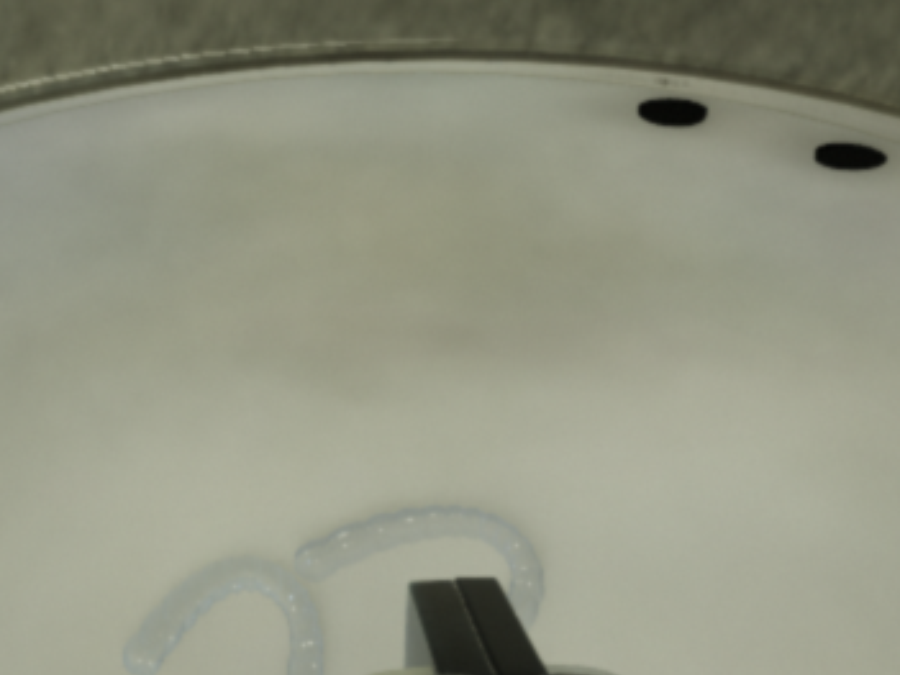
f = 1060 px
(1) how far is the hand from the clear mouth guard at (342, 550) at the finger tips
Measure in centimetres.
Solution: about 10.8 centimetres
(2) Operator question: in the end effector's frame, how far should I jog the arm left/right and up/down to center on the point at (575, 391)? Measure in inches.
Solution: right by 1.8 inches, up by 0.8 inches
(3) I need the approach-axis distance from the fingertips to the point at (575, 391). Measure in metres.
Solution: about 0.087 metres
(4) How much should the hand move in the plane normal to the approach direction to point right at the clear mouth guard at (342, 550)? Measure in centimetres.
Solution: left by 0.9 centimetres, down by 2.4 centimetres
